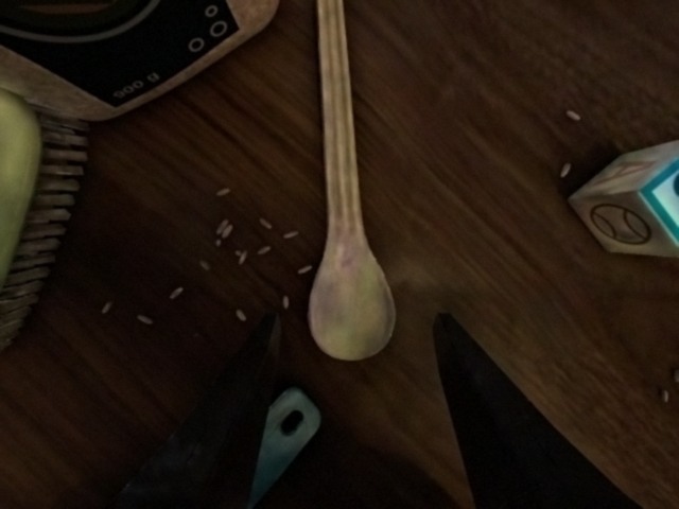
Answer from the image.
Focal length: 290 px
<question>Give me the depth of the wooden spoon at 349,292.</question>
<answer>around 12.6 centimetres</answer>
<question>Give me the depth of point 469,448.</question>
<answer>around 8.3 centimetres</answer>
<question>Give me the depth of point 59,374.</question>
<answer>around 12.9 centimetres</answer>
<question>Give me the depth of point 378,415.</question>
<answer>around 13.3 centimetres</answer>
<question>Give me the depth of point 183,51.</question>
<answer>around 10.0 centimetres</answer>
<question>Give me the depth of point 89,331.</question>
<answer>around 12.8 centimetres</answer>
